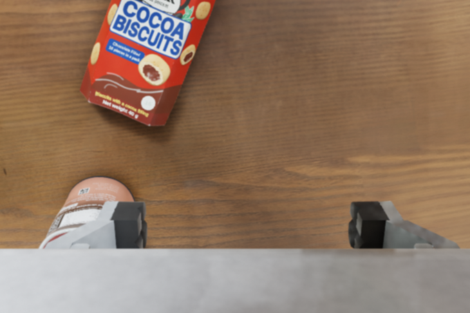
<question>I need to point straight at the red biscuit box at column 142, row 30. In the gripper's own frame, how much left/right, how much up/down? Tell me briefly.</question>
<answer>Go 75 millimeters to the left and 36 millimeters up.</answer>
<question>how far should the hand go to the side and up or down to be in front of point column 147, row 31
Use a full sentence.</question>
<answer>To line the gripper up with point column 147, row 31, it should move 71 millimeters to the left and 35 millimeters up.</answer>
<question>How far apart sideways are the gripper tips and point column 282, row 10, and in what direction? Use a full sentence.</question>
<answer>The off-center distance of point column 282, row 10 from the gripper centerline is 38 millimeters to the right.</answer>
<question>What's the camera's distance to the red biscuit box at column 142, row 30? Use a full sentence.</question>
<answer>Measured from the camera, the red biscuit box at column 142, row 30 is 401 millimeters away.</answer>
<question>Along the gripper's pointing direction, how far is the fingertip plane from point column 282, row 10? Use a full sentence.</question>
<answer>Only counting the approach direction, point column 282, row 10 is forward of the fingertip plane by 281 millimeters.</answer>
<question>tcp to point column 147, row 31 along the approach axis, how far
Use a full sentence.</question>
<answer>The fingertips would come level with point column 147, row 31 after a forward move of 228 millimeters.</answer>
